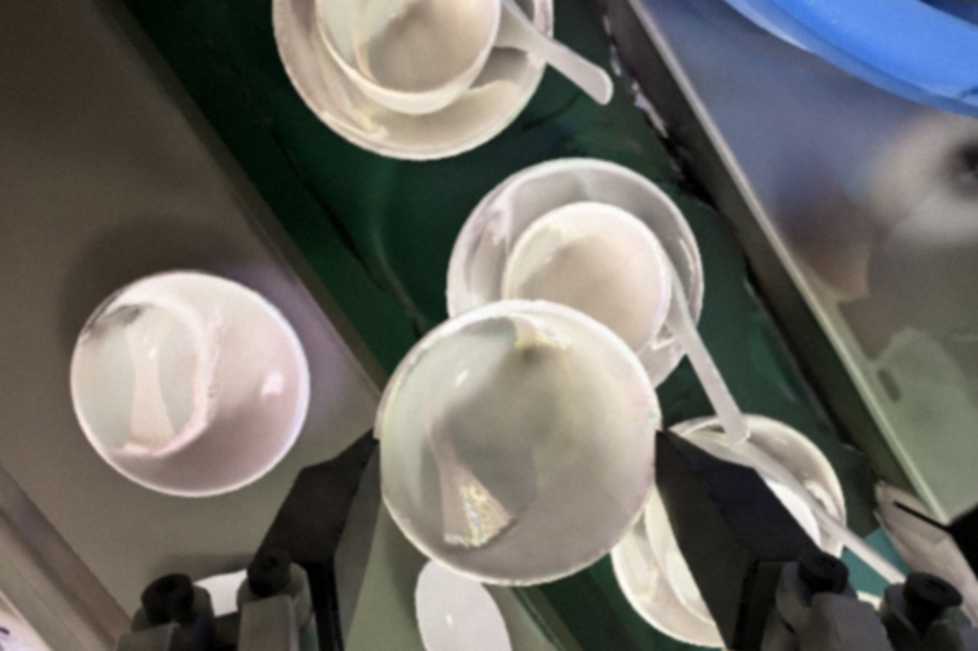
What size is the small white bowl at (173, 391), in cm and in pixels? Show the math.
True size ≈ 8.9 cm
Edge pixels: (70, 382), (310, 382)
Size in the image = 310 - 70 = 240 px
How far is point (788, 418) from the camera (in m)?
0.31
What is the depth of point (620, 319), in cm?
25.9
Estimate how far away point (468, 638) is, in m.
0.26
